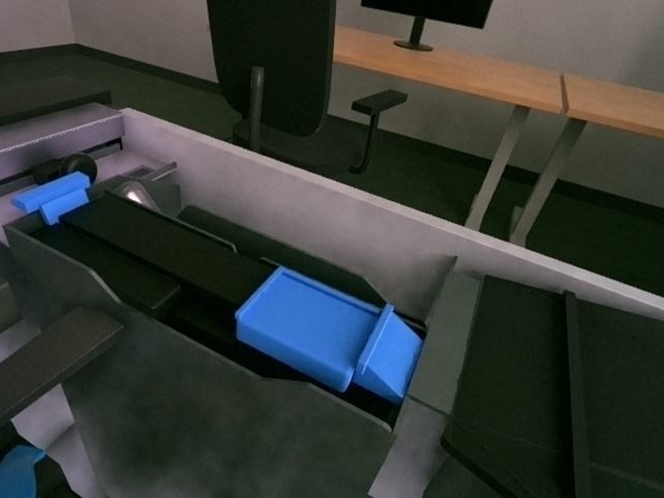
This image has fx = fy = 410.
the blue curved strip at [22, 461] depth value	8.9 centimeters
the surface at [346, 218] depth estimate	13.3 centimeters
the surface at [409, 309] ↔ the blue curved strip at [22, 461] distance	11.3 centimeters
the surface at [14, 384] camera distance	8.8 centimeters
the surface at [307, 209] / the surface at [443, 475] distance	11.6 centimeters
